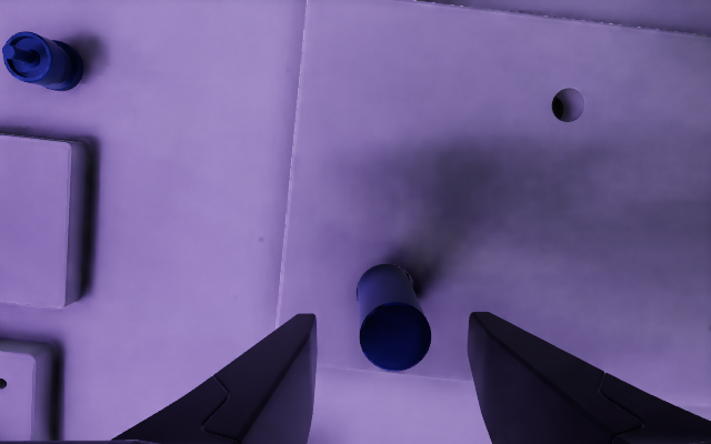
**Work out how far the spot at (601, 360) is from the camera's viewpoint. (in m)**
Approximately 0.146 meters

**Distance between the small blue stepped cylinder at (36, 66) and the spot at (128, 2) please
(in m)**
Approximately 0.032 meters

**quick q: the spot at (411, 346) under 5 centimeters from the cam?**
No

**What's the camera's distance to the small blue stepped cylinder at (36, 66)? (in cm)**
Approximately 13.6 centimeters

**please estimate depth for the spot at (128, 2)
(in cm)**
Approximately 14.6 centimeters

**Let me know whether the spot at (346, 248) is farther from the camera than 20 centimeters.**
No

